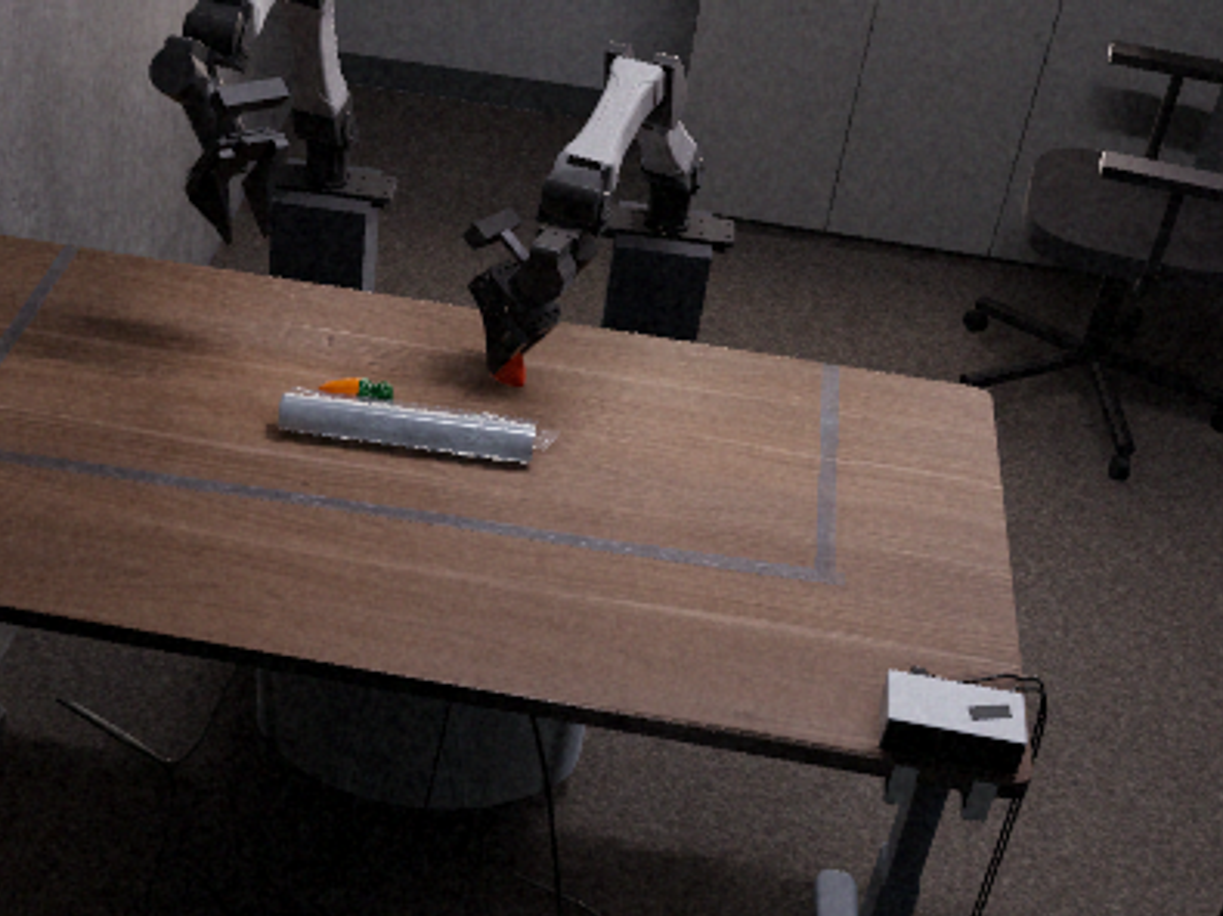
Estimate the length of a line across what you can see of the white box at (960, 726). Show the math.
True size ≈ 8.8 cm
Endpoints: (957, 764), (965, 680)
Apparent size = √((965 - 957)² + (764 - 680)²) = 84 px
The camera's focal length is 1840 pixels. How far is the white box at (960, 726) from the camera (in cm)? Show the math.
Depth = focal length × true size / apparent size = 1840 × 8.8 / 84 = 192.8 cm
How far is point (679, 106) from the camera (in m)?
2.337
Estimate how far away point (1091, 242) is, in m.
3.691
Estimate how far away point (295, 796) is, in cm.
297.8
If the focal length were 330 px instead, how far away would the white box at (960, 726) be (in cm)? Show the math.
Depth = focal length × true size / apparent size = 330 × 8.8 / 84 = 34.6 cm
